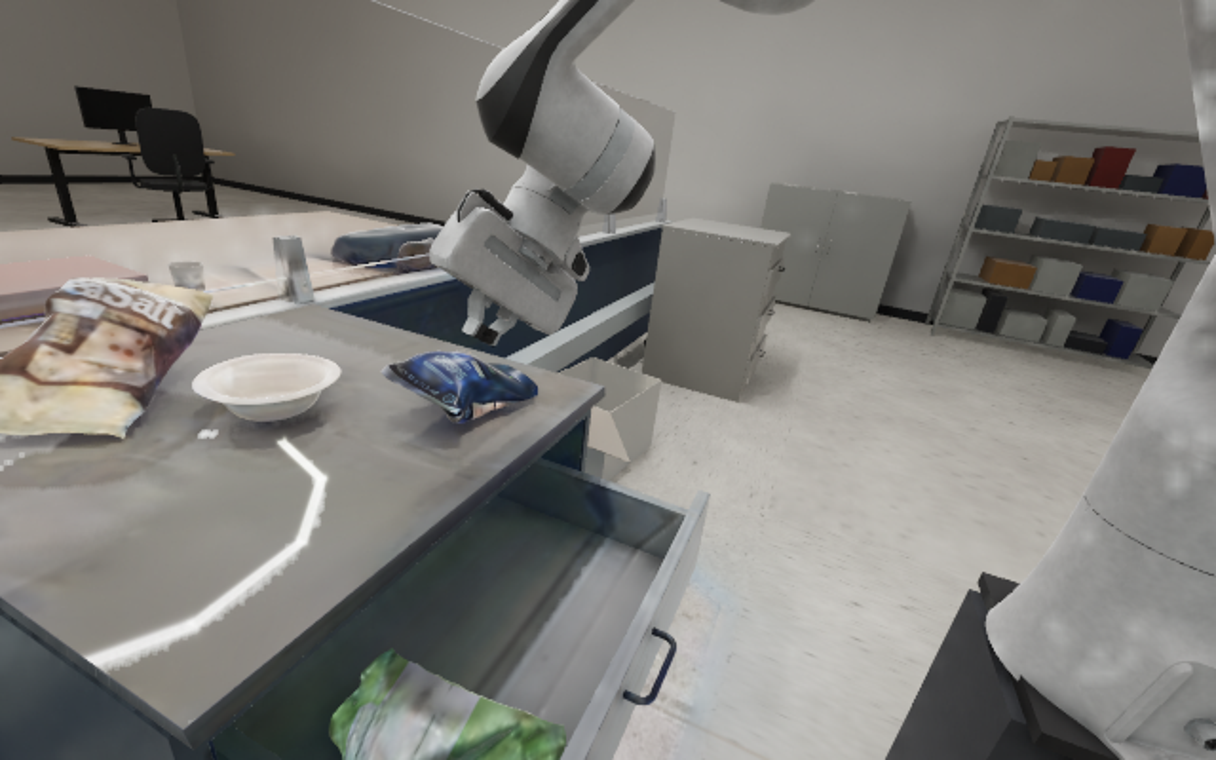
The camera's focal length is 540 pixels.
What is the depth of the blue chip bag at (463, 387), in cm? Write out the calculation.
Actual span: about 16.2 cm
Endpoints: (391, 363), (512, 404)
Span in the image = sqrt((512 - 391)^2 + (404 - 363)^2) = 128 px
Depth = focal length * actual span / span in the image = 540 * 16.2 / 128 = 68.3 cm
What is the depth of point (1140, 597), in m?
0.35
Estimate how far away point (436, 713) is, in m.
0.49
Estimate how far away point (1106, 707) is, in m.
0.36
